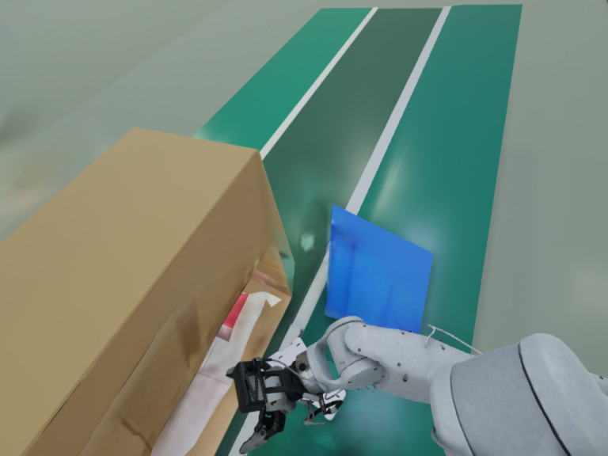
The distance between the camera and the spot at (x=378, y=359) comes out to 21.0in.
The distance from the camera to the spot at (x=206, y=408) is 30.9in.
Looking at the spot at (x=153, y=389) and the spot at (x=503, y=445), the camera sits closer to the spot at (x=503, y=445).
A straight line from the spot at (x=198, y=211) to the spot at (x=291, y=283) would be 17.4in long.
